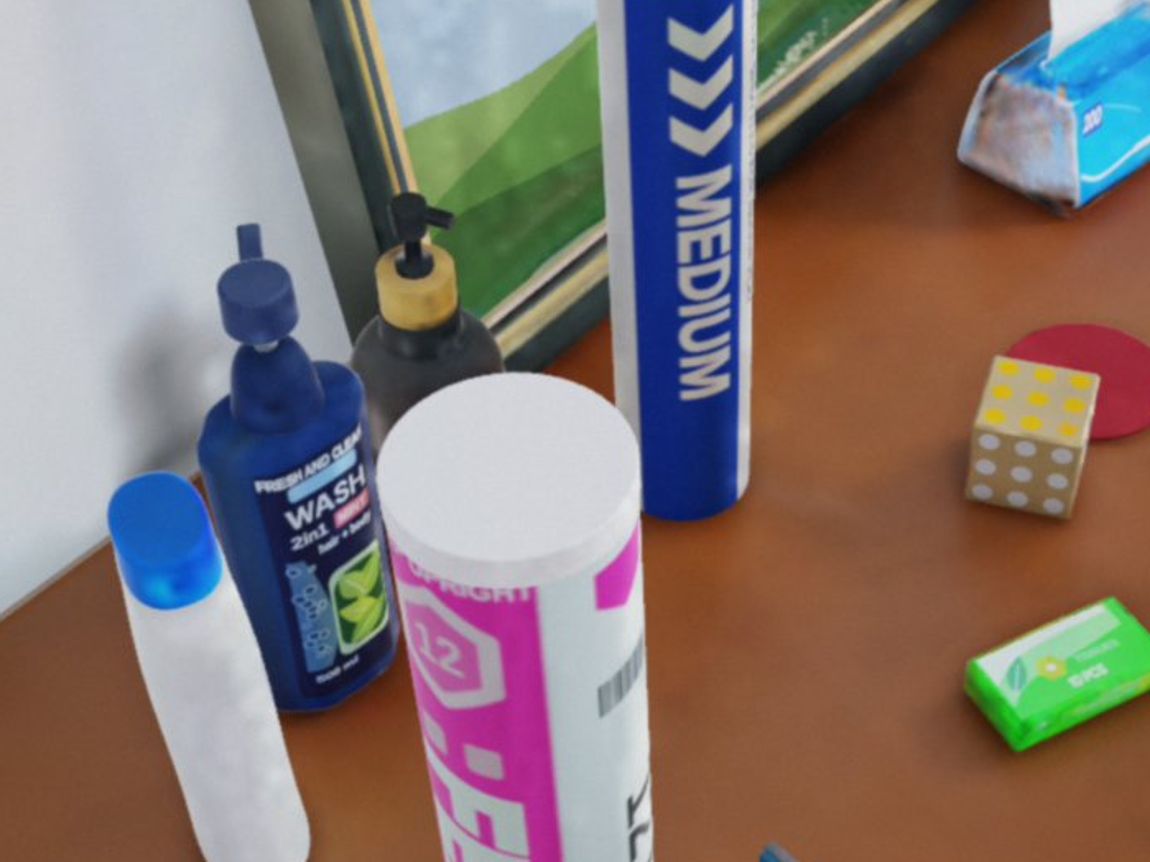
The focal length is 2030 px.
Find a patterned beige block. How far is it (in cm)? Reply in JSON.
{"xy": [1025, 469], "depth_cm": 102.3}
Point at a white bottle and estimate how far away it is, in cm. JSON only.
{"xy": [245, 816], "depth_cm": 87.6}
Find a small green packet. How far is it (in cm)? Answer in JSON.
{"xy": [1057, 675], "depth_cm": 94.8}
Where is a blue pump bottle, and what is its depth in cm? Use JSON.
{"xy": [255, 454], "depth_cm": 85.4}
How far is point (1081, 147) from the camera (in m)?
1.177
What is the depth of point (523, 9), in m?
1.032
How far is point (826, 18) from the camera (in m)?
1.253
